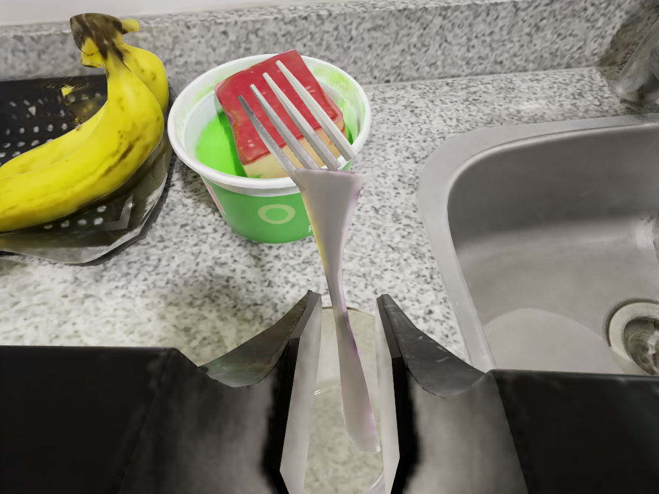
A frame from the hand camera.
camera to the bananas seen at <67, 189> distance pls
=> Its depth is about 31.6 cm.
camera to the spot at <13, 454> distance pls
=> Its depth is about 2.9 cm.
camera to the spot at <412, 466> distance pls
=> Its depth is about 7.9 cm.
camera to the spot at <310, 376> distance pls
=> Its depth is about 12.1 cm.
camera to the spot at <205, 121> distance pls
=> Its depth is about 32.4 cm.
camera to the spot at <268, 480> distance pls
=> Its depth is about 7.9 cm.
